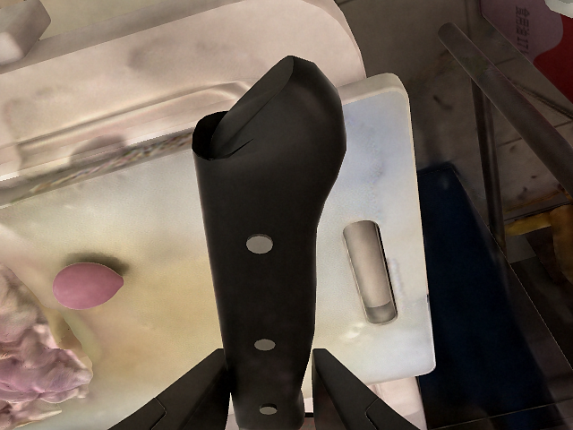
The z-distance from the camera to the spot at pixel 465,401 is 67.9 cm.
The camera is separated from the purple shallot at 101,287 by 22.8 cm.
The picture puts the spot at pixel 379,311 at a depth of 29.8 cm.
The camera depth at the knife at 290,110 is 7.4 cm.
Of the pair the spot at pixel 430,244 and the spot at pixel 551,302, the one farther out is the spot at pixel 551,302.
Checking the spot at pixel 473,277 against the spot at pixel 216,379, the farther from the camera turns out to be the spot at pixel 473,277.
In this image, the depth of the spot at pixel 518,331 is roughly 72.9 cm.
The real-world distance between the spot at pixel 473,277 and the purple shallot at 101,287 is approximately 71.2 cm.
